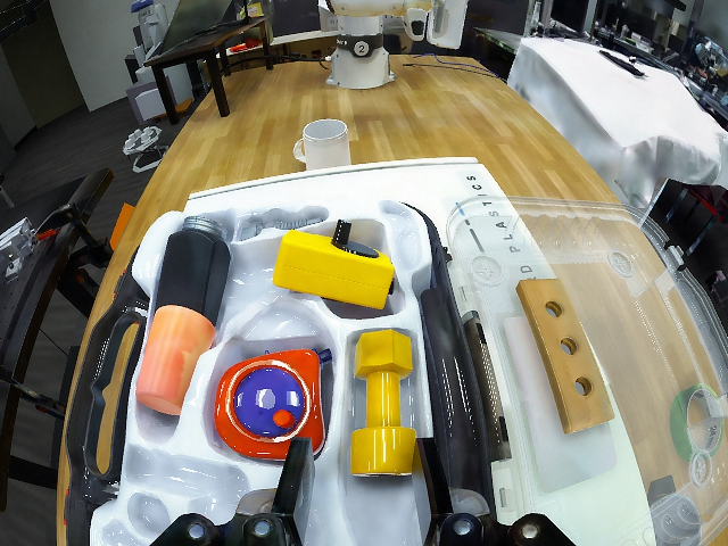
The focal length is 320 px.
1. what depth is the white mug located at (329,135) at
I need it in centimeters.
Roughly 48.3 centimeters.
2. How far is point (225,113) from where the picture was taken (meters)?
Roughly 0.675 meters.
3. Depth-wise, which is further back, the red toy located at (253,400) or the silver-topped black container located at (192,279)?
The silver-topped black container.
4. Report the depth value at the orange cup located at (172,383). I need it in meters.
Roughly 0.137 meters.
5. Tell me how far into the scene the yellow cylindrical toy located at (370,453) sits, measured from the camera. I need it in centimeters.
Roughly 11.4 centimeters.
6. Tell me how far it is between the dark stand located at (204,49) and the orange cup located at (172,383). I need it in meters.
Roughly 0.721 meters.
